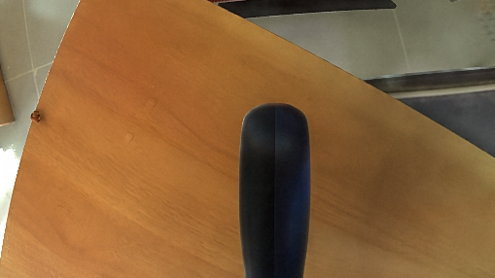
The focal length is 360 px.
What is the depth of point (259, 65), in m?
0.216
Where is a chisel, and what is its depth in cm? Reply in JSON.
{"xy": [278, 240], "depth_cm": 14.1}
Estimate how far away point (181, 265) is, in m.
0.225
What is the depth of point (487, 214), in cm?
22.2
